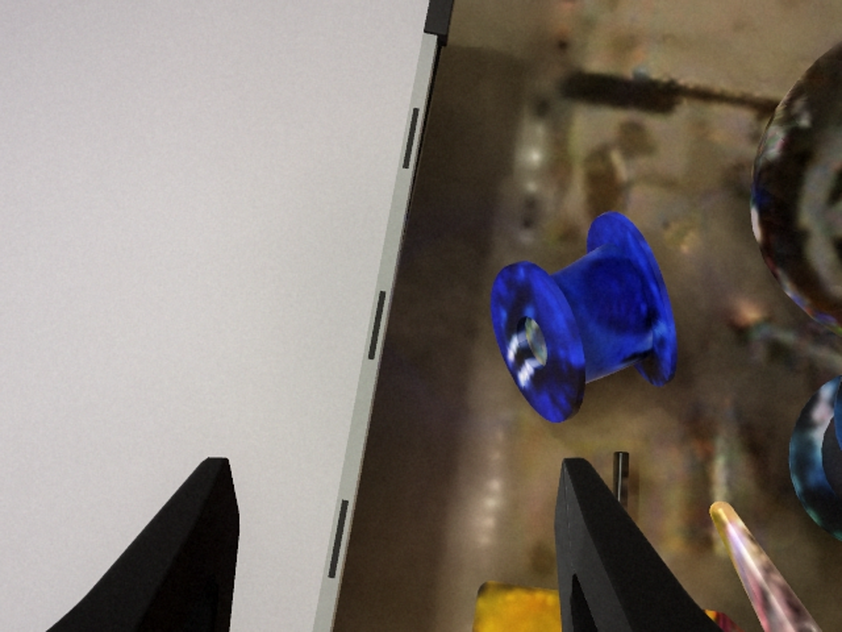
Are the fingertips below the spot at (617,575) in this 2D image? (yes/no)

No.

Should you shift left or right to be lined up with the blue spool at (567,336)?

Right.

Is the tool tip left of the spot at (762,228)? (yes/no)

Yes.

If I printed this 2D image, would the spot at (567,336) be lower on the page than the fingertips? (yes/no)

No.

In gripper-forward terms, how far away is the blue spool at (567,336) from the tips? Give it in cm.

8.0cm.

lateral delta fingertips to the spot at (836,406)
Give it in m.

0.100m right.

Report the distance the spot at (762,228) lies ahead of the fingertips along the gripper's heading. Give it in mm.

129mm.

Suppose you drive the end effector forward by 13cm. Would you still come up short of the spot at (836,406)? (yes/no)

No.

